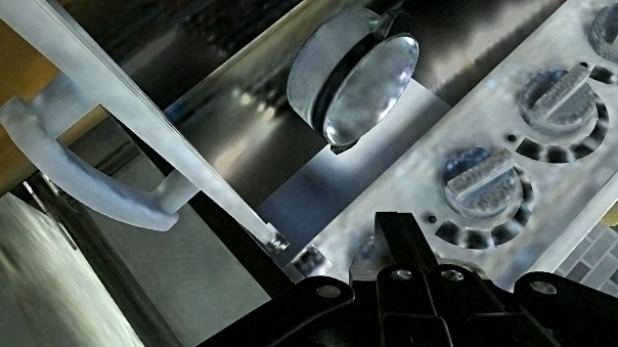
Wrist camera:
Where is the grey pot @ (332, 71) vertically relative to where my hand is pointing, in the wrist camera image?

Up 17 millimetres

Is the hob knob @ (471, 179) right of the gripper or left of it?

Right

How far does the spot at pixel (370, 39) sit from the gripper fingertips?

About 288 millimetres

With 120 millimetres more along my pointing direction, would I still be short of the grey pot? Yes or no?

Yes

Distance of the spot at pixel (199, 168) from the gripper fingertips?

About 75 millimetres

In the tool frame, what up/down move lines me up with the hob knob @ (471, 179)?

Down 17 millimetres

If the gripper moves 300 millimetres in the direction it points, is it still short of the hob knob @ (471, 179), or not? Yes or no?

No

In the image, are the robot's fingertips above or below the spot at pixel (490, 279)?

Above

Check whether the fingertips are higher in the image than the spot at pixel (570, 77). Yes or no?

No

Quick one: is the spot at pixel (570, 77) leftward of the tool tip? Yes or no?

No

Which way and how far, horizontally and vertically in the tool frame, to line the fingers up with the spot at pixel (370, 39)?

Right 33 millimetres, up 42 millimetres

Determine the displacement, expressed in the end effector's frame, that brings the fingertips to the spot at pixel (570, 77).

Right 127 millimetres, up 32 millimetres, forward 143 millimetres

